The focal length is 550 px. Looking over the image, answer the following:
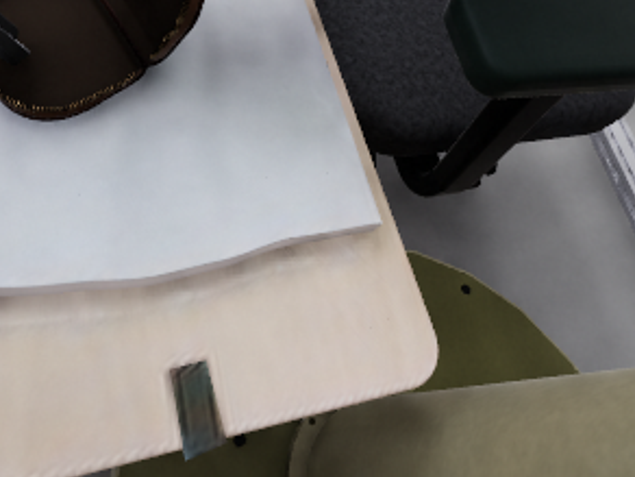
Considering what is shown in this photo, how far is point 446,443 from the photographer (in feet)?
1.224

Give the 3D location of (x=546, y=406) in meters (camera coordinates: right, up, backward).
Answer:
(0.110, -0.078, -0.320)

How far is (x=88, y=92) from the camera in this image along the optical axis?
11.91 inches

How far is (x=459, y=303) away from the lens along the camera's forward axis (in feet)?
2.287

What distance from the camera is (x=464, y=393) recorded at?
41.7 cm

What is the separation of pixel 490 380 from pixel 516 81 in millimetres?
413

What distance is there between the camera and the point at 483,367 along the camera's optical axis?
26.88 inches

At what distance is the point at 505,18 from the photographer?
36.2cm

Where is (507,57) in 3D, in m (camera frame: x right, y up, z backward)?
(0.115, 0.117, -0.351)

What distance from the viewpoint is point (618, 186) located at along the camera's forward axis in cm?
133.8

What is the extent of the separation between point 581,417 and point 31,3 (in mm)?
375

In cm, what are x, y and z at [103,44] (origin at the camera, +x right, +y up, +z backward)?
(-13.7, 12.4, -31.4)

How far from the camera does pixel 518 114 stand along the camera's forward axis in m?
0.521

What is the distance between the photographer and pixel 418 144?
2.200 feet
